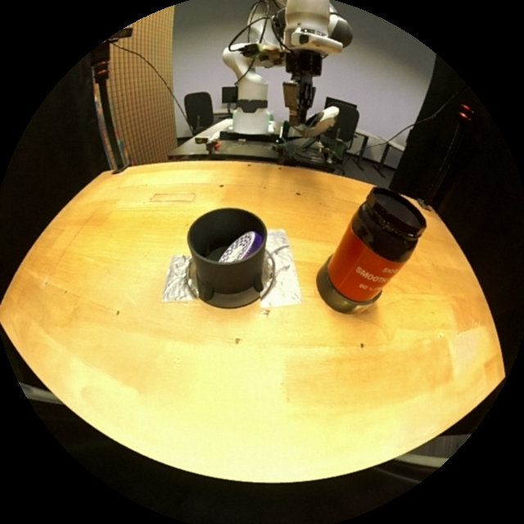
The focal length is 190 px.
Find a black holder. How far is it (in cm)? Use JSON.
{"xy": [213, 282], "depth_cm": 18.1}
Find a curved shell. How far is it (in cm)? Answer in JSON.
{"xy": [319, 125], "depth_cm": 49.2}
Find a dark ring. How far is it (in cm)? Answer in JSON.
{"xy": [328, 292], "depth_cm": 20.2}
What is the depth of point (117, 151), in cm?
38.7
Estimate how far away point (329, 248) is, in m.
0.268
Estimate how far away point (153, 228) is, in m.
0.271
